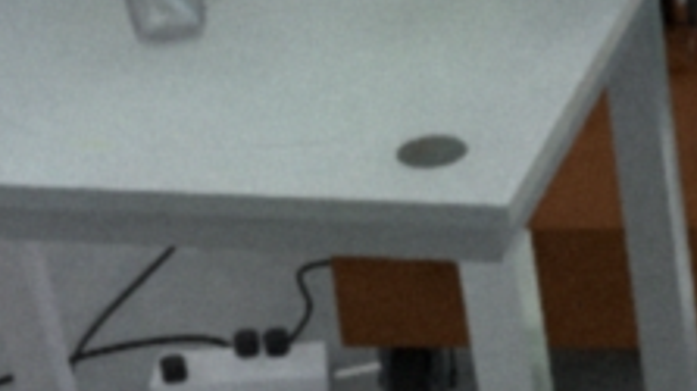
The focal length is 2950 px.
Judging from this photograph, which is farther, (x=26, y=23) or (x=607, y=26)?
(x=26, y=23)

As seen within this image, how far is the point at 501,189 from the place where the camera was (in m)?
2.438

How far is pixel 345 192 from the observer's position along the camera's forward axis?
246.7 centimetres

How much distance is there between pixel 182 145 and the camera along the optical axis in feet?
8.495

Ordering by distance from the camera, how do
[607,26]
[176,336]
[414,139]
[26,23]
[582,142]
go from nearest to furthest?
1. [414,139]
2. [607,26]
3. [26,23]
4. [582,142]
5. [176,336]

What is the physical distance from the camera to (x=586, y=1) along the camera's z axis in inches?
109.14

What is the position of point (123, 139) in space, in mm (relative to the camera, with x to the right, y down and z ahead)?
(-200, -50, 2616)

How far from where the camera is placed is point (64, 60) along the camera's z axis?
279.2 centimetres

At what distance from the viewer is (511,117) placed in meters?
2.562

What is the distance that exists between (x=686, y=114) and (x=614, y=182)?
7.62 inches

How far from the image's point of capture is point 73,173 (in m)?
2.563

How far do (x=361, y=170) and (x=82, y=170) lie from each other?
25.1 cm

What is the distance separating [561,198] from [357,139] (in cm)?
87.9

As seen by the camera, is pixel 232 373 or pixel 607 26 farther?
pixel 232 373

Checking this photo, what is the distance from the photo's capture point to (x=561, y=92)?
259.6cm

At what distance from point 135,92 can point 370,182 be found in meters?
0.324

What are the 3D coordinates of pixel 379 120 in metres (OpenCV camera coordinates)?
(0.027, -0.066, 2.588)

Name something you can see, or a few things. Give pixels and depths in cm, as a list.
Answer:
- white power strip (223, 386): 369.7 cm
